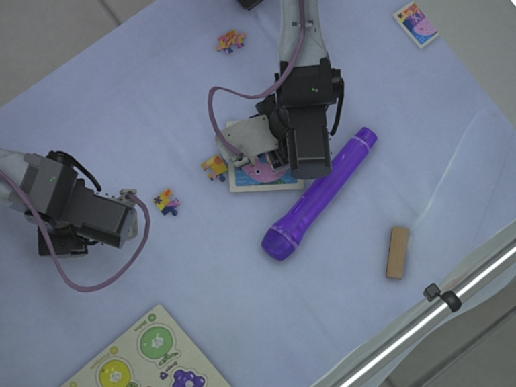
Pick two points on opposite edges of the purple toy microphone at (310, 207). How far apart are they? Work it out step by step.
Physical size ~ 24.1 cm
Edge pixels: (268, 254), (376, 135)
Size in the image = sqrt((376 - 268)**2 + (254 - 135)**2) = 161 px
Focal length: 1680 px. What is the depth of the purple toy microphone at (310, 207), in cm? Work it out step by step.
Distance = focal length * physical size / size in the image = 1680 * 24.1 / 161 = 251.5 cm
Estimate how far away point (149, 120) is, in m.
2.496
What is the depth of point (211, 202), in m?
2.467
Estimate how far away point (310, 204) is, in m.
2.423
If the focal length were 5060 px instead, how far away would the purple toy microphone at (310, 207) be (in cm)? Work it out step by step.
Distance = focal length * physical size / size in the image = 5060 * 24.1 / 161 = 757.4 cm
